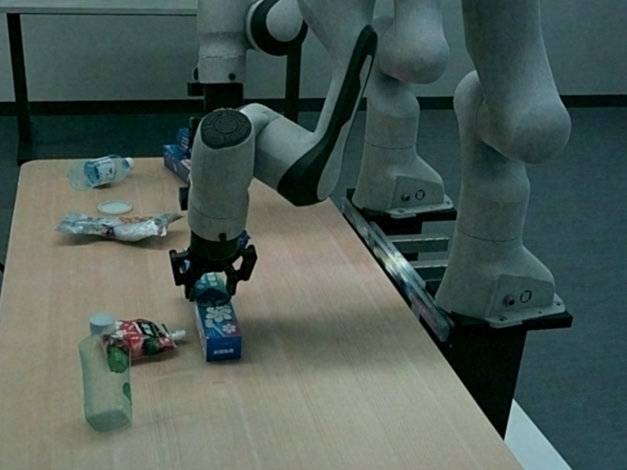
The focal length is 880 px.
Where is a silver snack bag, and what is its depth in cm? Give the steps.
Position in the image: (135, 228)
Opposite edges: (58, 227), (167, 226)
Size in the image = √((167 − 58)² + (227 − 226)²) = 109 px
Real size ≈ 21.5 cm
Distance from the camera = focal length × real size / size in the image = 880 × 21.5 / 109 = 173.6 cm
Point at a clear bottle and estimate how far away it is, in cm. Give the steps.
Position in the image: (109, 401)
Opposite edges: (82, 382), (130, 378)
Size in the image = √((130 − 82)² + (382 − 378)²) = 48 px
Real size ≈ 6.5 cm
Distance from the camera = focal length × real size / size in the image = 880 × 6.5 / 48 = 119.2 cm
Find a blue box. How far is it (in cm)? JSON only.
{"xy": [216, 330], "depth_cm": 133.6}
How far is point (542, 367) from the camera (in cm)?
278.4
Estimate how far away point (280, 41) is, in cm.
152.1
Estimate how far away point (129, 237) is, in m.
1.713
